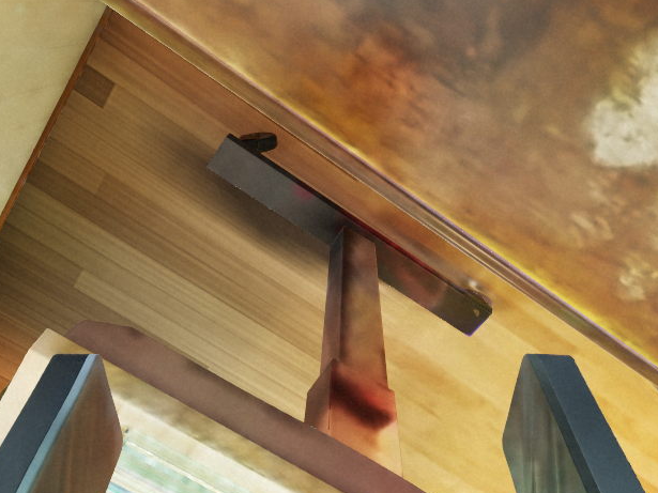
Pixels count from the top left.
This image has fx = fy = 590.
**Question:** right shift needed to reach the point at x=548, y=294?
**Answer:** Yes.

**Question:** right shift needed to reach the point at x=657, y=325?
**Answer:** Yes.

